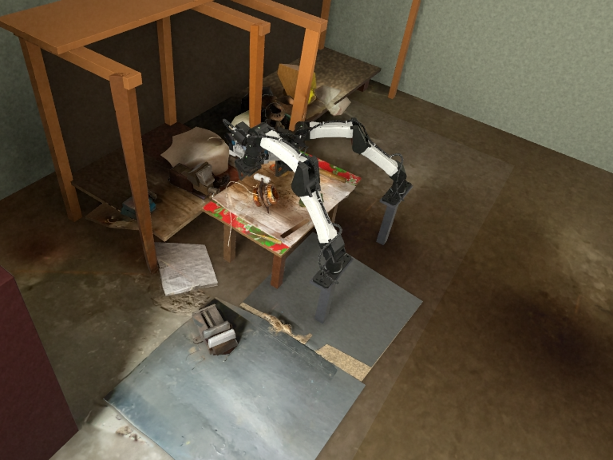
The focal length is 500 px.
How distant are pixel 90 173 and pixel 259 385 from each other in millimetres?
1268

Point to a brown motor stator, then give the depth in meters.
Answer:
[261,196], 2.059 meters

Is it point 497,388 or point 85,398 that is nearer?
point 85,398

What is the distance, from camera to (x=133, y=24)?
6.062ft

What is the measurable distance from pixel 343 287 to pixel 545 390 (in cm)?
93.9

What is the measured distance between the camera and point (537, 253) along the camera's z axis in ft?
8.700

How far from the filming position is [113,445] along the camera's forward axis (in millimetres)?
1675

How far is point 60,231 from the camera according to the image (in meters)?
2.349

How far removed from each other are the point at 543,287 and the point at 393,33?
2.145 m

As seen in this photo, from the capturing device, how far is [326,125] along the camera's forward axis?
207.4 cm

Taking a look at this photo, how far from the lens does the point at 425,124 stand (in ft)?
11.521

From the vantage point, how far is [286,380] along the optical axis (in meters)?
1.920

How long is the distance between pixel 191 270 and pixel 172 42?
3.785 feet

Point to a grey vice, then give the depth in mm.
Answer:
(223, 335), 1901 mm

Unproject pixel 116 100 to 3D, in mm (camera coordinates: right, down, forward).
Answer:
(-629, -429, 1639)

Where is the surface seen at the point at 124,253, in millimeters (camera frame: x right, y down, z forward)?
(-845, 109, 2297)

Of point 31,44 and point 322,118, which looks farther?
point 322,118

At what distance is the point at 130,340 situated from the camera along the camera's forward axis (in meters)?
1.971

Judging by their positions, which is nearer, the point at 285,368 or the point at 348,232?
the point at 285,368

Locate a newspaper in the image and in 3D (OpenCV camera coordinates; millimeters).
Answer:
(175, 263), at (-597, 155, 2270)
